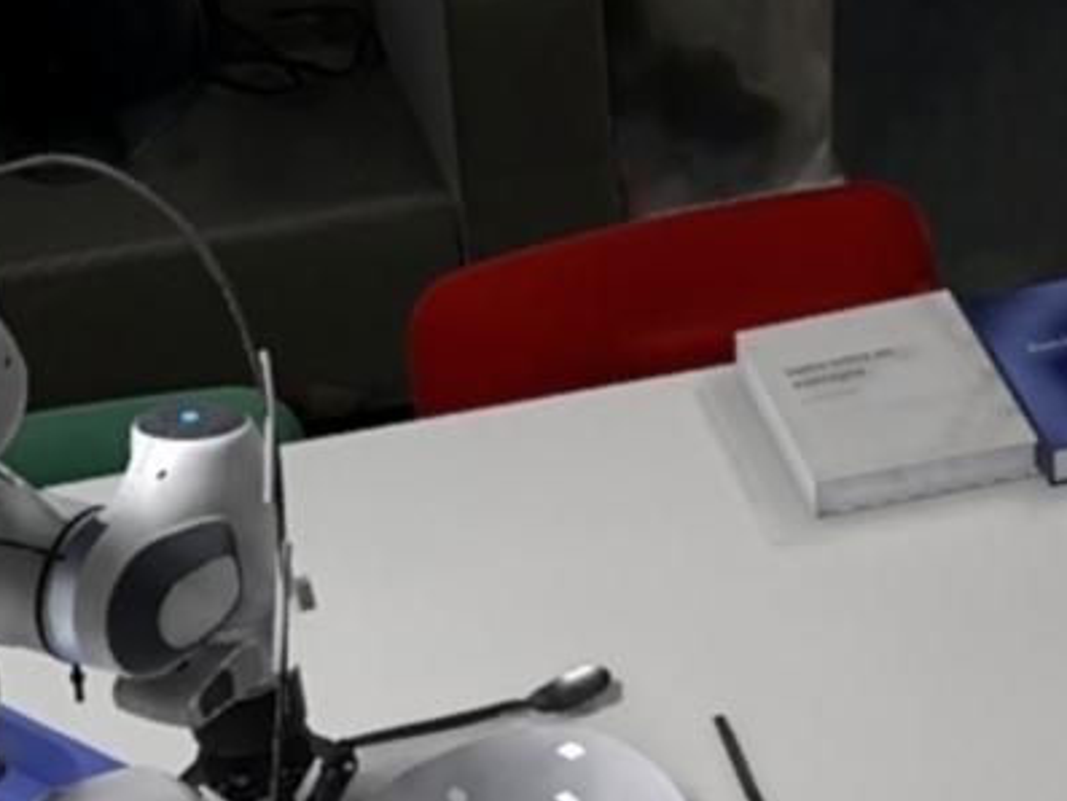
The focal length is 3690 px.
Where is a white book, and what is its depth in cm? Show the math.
Position in the image: (885, 417)
Edges: (769, 428), (1002, 381)
Apparent size = sqrt((1002 - 769)^2 + (428 - 381)^2) = 238 px
True size ≈ 18.8 cm
Depth = focal length * true size / apparent size = 3690 * 18.8 / 238 = 291.5 cm
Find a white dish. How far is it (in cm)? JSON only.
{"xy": [549, 796], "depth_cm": 252.0}
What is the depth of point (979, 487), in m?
2.845
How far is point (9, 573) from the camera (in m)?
2.226
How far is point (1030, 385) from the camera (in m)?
2.903
